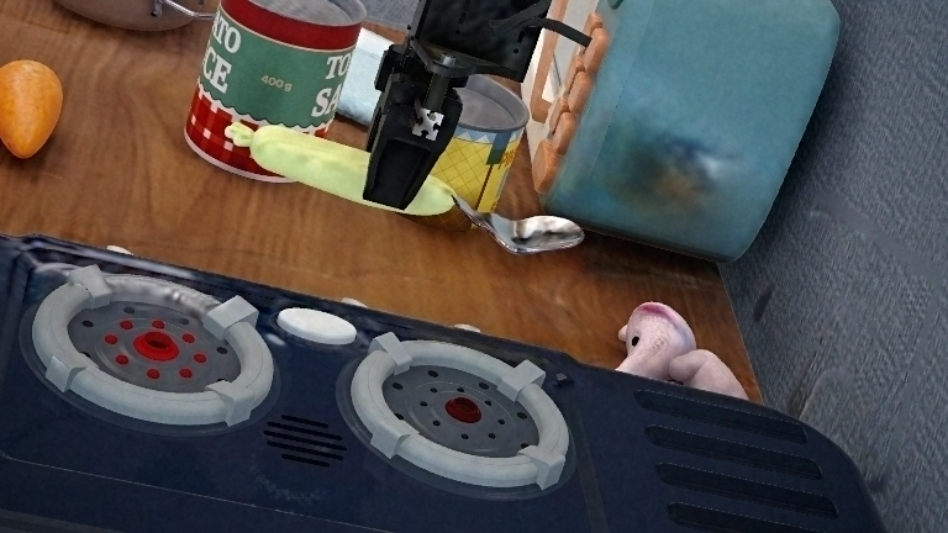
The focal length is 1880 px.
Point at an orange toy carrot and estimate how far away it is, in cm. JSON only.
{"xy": [26, 90], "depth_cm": 81.7}
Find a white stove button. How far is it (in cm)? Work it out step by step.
Position in the image: (300, 320)
Edges: (278, 316), (355, 335)
Apparent size = sqrt((355 - 278)^2 + (335 - 316)^2) = 79 px
True size: about 3.0 cm
Depth = focal length * true size / apparent size = 1880 * 3.0 / 79 = 71.4 cm
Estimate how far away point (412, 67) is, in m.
0.74
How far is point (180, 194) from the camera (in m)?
0.84
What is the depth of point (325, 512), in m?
0.61
